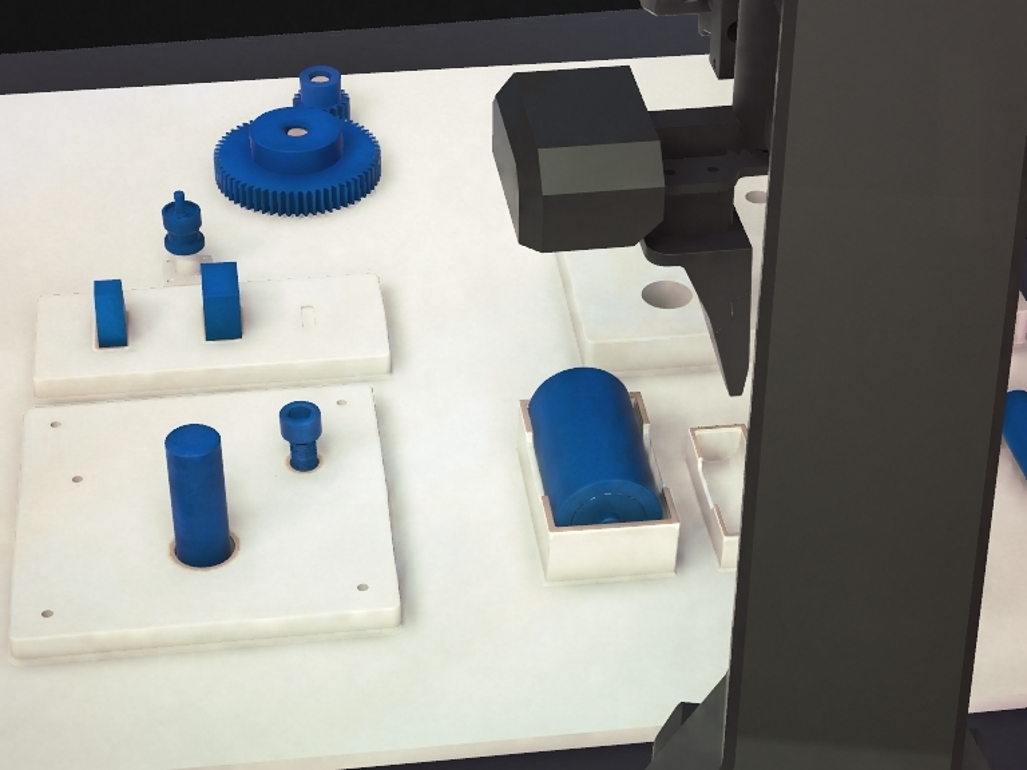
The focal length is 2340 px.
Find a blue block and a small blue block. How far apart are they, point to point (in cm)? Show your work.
Blue block: at (214, 281), depth ≈ 77.4 cm
Small blue block: at (112, 297), depth ≈ 76.8 cm
Difference across the image ≈ 3.3 cm
Depth difference = 77.4 - 76.8 = 0.6 cm
Total distance = sqrt(difference across the image^2 + depth difference^2) = sqrt(3.3^2 + 0.6^2) = 3.4 cm
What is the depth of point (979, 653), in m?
0.667
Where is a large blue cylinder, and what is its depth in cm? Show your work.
Location: (605, 471)
Opposite edges: (539, 466), (641, 436)
Size in the image = sqrt((641 - 539)^2 + (466 - 436)^2) = 106 px
Physical size ≈ 3.2 cm
Distance = focal length * physical size / size in the image = 2340 * 3.2 / 106 = 70.6 cm
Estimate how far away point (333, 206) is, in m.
0.860
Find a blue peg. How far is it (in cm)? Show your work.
Location: (191, 460)
Opposite edges: (171, 498), (225, 492)
Size in the image = sqrt((225 - 171)^2 + (498 - 492)^2) = 54 px
Physical size ≈ 1.6 cm
Distance = focal length * physical size / size in the image = 2340 * 1.6 / 54 = 69.3 cm
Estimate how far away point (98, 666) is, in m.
0.661
